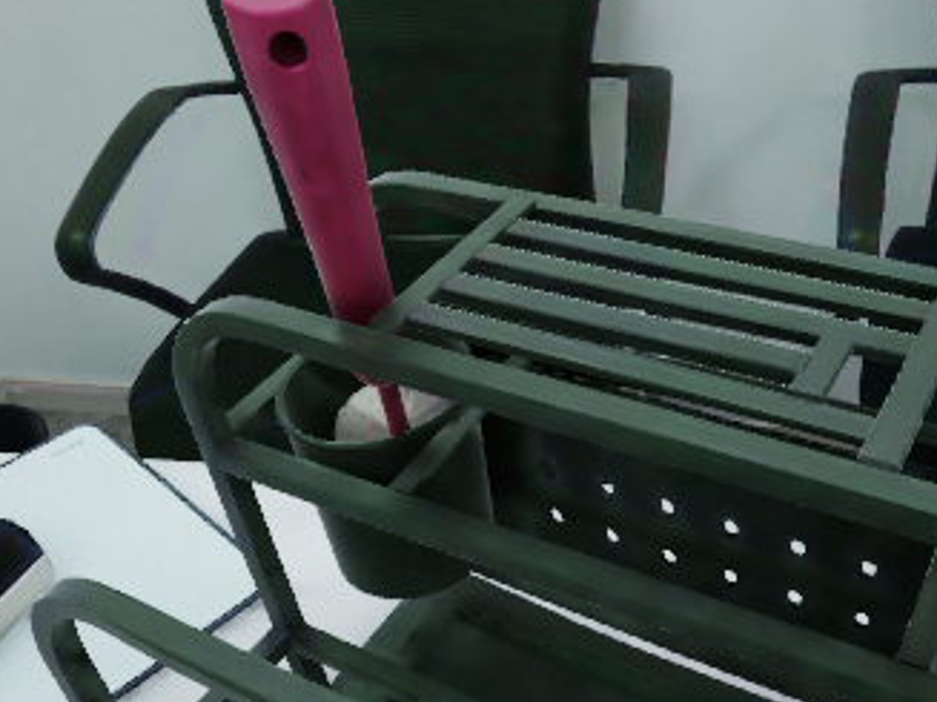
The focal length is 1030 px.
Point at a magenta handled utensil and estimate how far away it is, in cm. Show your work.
Location: (273, 53)
Edge pixels: (272, 147), (358, 122)
Span in pixels = sqrt((358 - 272)^2 + (147 - 122)^2) = 90 px
Physical span: about 2.1 cm
Distance from the camera = focal length * physical span / span in pixels = 1030 * 2.1 / 90 = 24.0 cm
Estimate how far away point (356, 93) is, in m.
1.190
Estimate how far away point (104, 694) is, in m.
0.355
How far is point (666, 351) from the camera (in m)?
0.280
